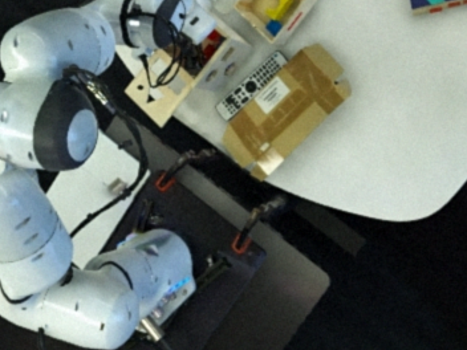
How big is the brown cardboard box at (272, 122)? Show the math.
Actual size ≈ 31.5 cm
Edges: (234, 159), (336, 62)
Size in pixels = √((336 − 234)² + (159 − 62)²) = 141 px
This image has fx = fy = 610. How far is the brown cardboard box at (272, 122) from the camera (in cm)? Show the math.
Depth = focal length × actual size ÷ size in pixels = 610 × 31.5 ÷ 141 = 136.3 cm
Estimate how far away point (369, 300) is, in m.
2.093
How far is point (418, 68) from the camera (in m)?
1.321
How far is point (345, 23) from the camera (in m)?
1.372
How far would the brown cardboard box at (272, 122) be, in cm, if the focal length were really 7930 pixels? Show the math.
Depth = focal length × actual size ÷ size in pixels = 7930 × 31.5 ÷ 141 = 1771.6 cm
